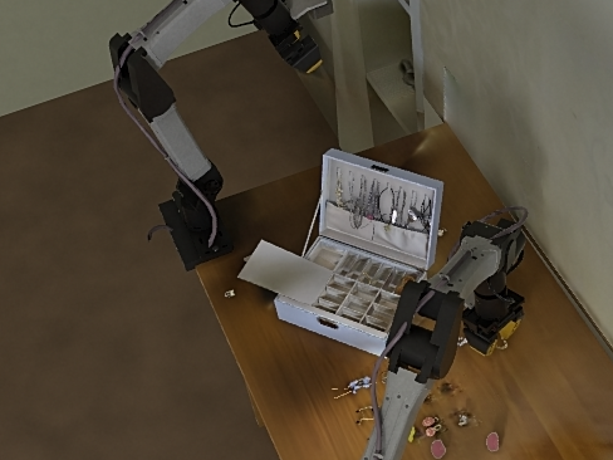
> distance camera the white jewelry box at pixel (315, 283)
202 centimeters
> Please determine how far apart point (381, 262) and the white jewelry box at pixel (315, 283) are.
13 centimeters
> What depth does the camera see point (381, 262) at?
205 centimeters
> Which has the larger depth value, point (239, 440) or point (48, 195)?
point (48, 195)
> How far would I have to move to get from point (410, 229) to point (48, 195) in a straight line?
170 centimeters
